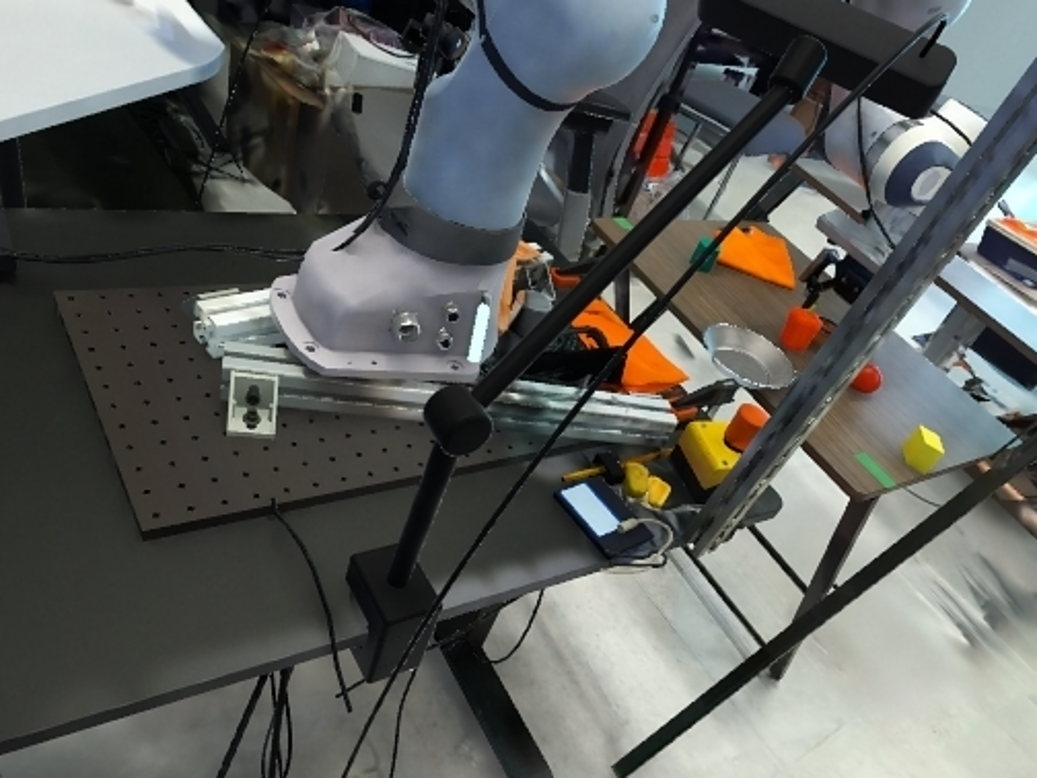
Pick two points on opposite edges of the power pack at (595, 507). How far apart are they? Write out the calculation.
True size ≈ 9.0 cm
Edges: (575, 483), (632, 549)
Size in the image = sqrt((632 - 575)^2 + (549 - 483)^2) = 87 px
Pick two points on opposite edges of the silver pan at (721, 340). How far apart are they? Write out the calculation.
True size ≈ 13.4 cm
Edges: (703, 336), (792, 380)
Size in the image = sqrt((792 - 703)^2 + (380 - 336)^2) = 99 px
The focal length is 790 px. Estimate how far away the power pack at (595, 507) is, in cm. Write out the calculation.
Depth = focal length * true size / size in the image = 790 * 9.0 / 87 = 81.7 cm
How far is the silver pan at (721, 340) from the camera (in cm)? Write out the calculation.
Depth = focal length * true size / size in the image = 790 * 13.4 / 99 = 106.9 cm
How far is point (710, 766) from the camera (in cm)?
148.1
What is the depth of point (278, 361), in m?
0.72
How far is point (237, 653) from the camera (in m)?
0.56
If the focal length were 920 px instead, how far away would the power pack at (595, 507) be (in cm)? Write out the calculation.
Depth = focal length * true size / size in the image = 920 * 9.0 / 87 = 95.2 cm
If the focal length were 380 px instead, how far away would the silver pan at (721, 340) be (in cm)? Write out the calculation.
Depth = focal length * true size / size in the image = 380 * 13.4 / 99 = 51.4 cm
